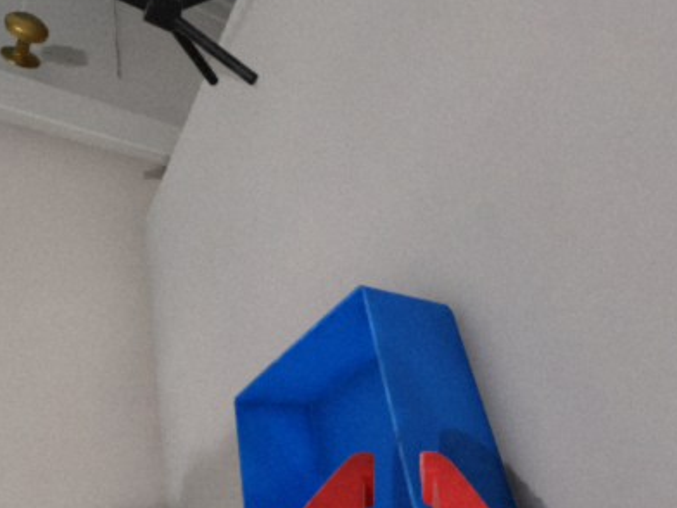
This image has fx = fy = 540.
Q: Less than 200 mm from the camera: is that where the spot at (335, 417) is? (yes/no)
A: No.
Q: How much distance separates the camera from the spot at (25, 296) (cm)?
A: 50 cm.
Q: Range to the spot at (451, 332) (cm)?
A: 20 cm.
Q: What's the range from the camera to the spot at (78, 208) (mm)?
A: 620 mm.
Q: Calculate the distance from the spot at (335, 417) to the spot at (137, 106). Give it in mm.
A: 711 mm.
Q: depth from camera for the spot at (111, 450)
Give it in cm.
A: 44 cm.
